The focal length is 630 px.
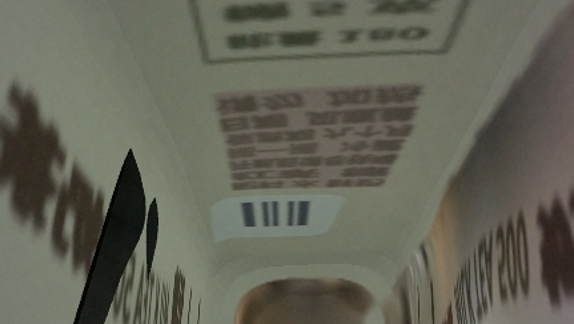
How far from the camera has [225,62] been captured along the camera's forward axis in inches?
3.37

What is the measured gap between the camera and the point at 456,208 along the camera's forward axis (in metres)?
0.11

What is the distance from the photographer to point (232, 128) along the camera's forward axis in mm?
103

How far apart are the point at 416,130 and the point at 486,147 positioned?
0.54 inches

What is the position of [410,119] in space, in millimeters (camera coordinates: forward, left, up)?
(101, -20, 7)

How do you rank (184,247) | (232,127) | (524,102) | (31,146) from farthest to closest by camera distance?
(184,247) → (232,127) → (524,102) → (31,146)

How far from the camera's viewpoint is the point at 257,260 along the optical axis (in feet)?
0.62

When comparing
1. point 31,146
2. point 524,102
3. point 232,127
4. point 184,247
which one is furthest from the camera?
point 184,247

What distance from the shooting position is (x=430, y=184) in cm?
12.2

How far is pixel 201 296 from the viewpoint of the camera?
17.2 cm

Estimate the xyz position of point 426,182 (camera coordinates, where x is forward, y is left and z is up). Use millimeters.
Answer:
(122, -27, -4)

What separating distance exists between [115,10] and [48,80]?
0.01 meters

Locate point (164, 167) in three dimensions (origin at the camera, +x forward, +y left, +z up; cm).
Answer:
(10.2, 2.0, -0.1)

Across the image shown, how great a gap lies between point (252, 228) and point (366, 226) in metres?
0.03

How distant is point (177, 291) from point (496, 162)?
72 millimetres

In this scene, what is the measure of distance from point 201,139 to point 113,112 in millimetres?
26

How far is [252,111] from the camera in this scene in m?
0.10

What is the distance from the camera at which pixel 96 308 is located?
0.07 meters

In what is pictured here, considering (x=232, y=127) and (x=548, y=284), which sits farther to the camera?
(x=232, y=127)

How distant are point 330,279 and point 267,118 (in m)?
0.10

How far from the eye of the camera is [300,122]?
10.2cm

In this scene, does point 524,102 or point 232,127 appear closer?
point 524,102

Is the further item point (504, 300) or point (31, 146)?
point (504, 300)
